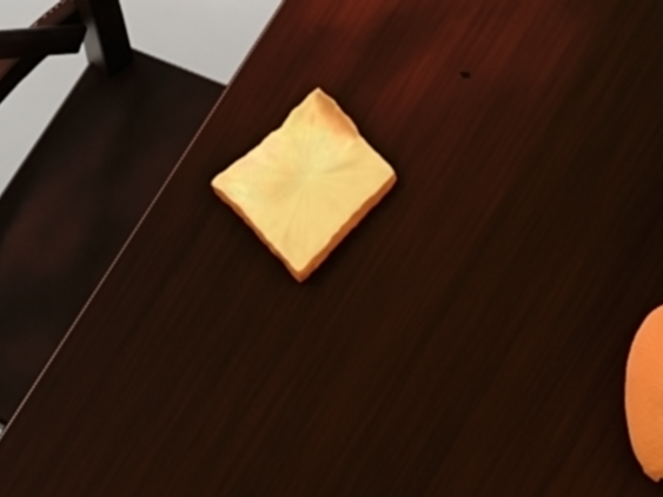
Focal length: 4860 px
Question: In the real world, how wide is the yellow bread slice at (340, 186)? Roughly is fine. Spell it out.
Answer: Eleven centimetres.

